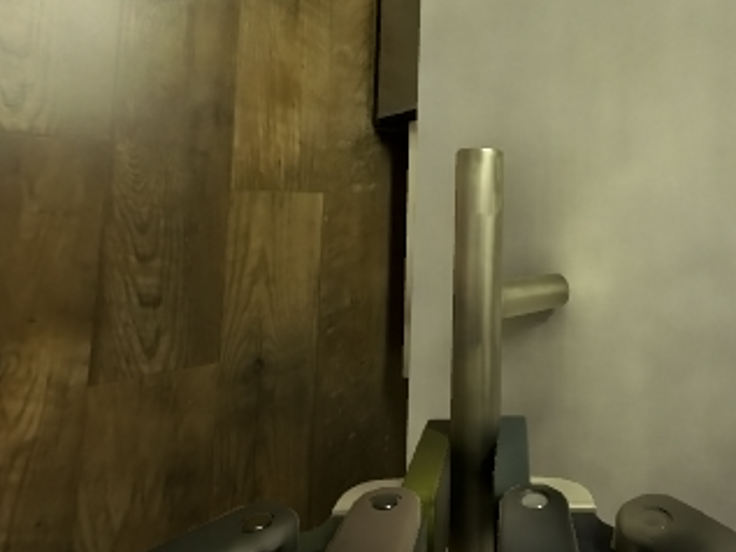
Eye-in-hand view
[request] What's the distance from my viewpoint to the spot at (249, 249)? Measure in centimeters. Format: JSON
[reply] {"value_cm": 88.7}
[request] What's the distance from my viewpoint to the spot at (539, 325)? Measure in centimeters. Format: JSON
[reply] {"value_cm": 13.9}
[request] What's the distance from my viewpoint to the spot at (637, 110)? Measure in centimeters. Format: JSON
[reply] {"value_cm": 10.2}
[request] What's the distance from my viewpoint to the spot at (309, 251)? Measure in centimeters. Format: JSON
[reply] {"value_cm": 93.3}
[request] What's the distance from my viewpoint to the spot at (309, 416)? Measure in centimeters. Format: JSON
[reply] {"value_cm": 97.9}
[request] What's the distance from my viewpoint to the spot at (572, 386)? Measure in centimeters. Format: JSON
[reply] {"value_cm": 13.1}
